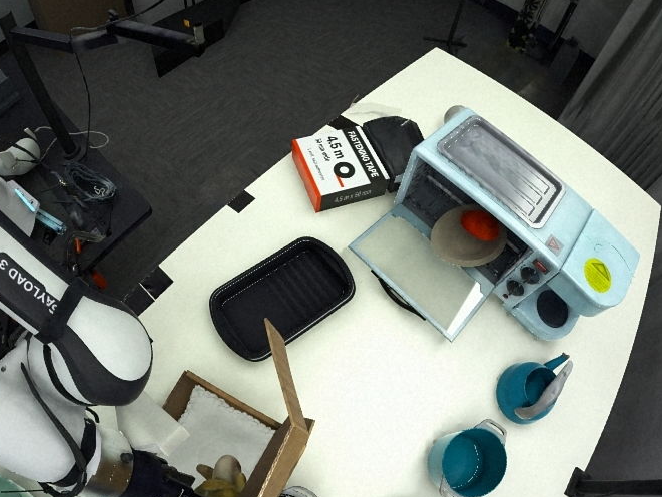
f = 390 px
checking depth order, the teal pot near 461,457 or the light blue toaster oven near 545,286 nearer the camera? Pretty sure it's the teal pot.
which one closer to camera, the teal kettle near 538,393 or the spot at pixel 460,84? That's the teal kettle near 538,393.
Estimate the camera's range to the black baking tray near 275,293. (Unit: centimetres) 70.5 cm.
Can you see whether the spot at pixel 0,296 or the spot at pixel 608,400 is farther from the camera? That's the spot at pixel 608,400.
